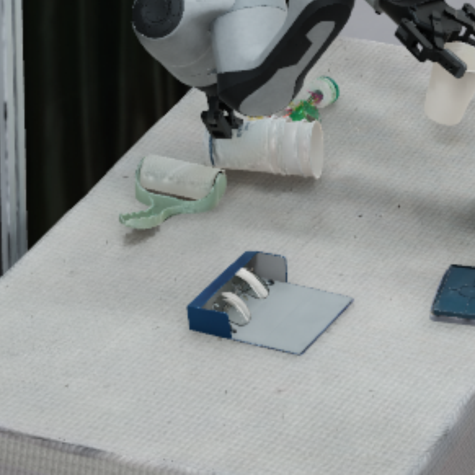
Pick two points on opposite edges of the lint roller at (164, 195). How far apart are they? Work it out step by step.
Real size ~ 10.4 cm
Edges: (135, 189), (216, 206)
Size in pixels = sqrt((216 - 135)**2 + (206 - 189)**2) = 83 px
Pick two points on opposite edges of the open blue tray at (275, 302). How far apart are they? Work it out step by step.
Real size ~ 15.6 cm
Edges: (207, 286), (337, 317)
Size in pixels = sqrt((337 - 207)**2 + (317 - 286)**2) = 134 px
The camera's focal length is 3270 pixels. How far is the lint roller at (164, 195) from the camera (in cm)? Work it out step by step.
Depth = focal length * real size / size in pixels = 3270 * 10.4 / 83 = 409.7 cm
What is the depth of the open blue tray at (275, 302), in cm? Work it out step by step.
Depth = focal length * real size / size in pixels = 3270 * 15.6 / 134 = 380.7 cm
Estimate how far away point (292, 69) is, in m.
3.805
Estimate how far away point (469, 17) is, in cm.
426.2
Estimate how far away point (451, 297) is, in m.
3.842
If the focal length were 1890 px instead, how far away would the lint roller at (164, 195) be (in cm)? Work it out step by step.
Depth = focal length * real size / size in pixels = 1890 * 10.4 / 83 = 236.8 cm
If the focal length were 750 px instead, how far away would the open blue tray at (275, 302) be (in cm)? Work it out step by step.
Depth = focal length * real size / size in pixels = 750 * 15.6 / 134 = 87.3 cm
